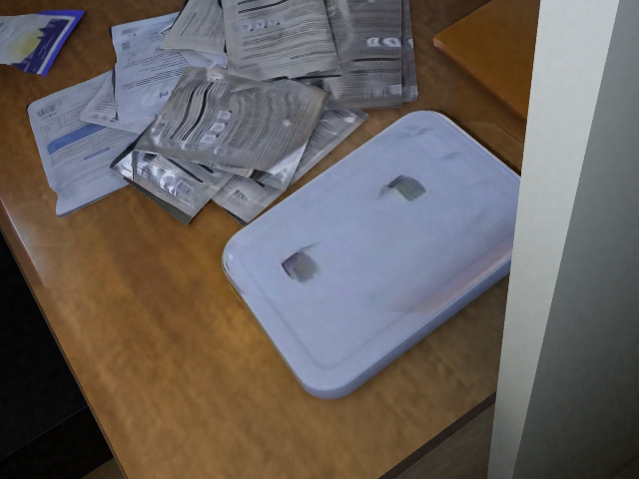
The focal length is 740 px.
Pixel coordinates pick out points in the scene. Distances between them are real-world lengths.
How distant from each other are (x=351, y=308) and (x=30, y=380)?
834 millimetres

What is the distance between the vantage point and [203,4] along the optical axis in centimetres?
83.7

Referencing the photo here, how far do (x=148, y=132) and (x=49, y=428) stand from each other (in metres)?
0.66

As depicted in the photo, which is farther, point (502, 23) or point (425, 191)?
point (502, 23)

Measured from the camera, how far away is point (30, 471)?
124.1 centimetres

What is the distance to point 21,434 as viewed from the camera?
1188 mm

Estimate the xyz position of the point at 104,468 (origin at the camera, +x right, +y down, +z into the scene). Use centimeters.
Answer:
(-40.9, 43.6, 140.5)

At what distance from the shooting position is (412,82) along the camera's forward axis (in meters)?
0.74

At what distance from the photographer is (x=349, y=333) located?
0.59 m

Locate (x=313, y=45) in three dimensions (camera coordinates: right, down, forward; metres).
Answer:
(-0.007, -0.200, 0.766)

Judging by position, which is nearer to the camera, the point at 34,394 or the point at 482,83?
the point at 482,83

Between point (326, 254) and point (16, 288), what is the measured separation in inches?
35.58

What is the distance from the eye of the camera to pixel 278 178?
2.275ft

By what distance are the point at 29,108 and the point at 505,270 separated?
1.777ft

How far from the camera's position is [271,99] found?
0.74 m

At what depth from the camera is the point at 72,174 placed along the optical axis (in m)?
0.75

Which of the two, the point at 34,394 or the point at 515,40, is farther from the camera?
the point at 34,394

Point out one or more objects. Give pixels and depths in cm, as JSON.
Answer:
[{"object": "crinkled silver packet", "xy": [220, 117], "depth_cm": 73.7}, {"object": "white box lid", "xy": [316, 296], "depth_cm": 61.5}, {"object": "shiny silver packet", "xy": [160, 181], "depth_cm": 71.4}, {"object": "pale packet", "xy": [148, 84], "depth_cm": 79.0}]
